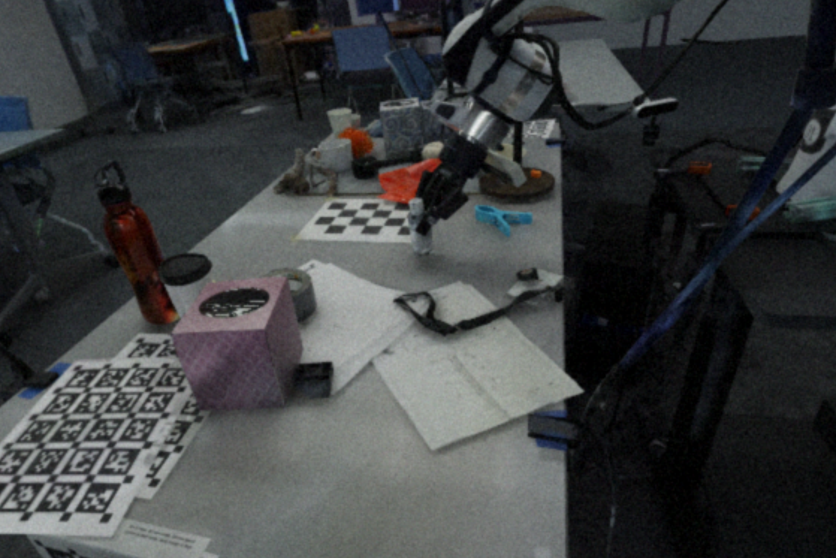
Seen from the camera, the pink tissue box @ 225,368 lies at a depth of 62 cm.
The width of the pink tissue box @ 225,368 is 17 cm.
